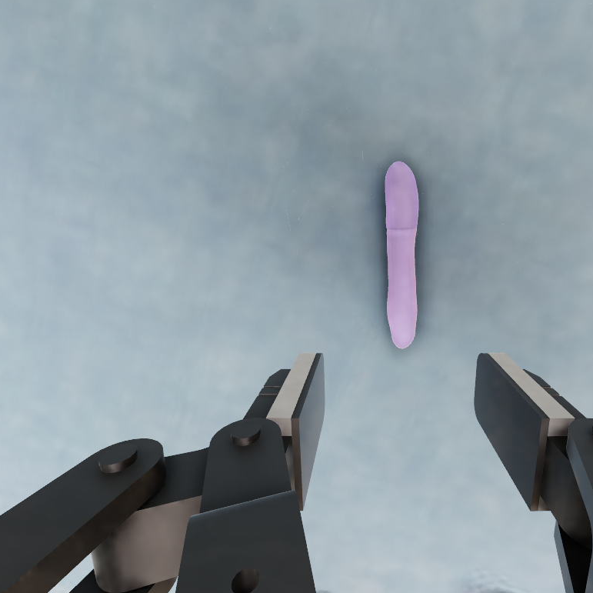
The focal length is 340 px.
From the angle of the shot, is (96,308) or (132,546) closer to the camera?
(132,546)

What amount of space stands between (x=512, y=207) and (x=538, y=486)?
0.449 ft

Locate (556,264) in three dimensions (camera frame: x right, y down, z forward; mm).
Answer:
(137, -17, 151)

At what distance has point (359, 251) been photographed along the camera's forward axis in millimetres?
176

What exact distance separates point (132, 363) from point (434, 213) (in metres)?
0.190

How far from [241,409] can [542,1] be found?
0.840 ft

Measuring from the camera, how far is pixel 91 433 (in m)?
0.240

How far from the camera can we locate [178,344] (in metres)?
0.213

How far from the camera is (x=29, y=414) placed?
9.71 inches

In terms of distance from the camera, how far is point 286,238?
184 mm

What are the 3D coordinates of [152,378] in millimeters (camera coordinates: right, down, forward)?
(-76, 47, 222)

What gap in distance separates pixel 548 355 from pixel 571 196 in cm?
8.5

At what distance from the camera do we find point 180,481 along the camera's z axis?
6.3cm

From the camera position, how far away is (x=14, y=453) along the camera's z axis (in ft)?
0.841

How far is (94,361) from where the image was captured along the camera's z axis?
22.8 cm

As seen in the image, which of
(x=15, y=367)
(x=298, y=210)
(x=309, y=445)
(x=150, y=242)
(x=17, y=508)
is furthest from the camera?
(x=15, y=367)

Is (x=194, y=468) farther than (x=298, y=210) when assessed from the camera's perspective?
No
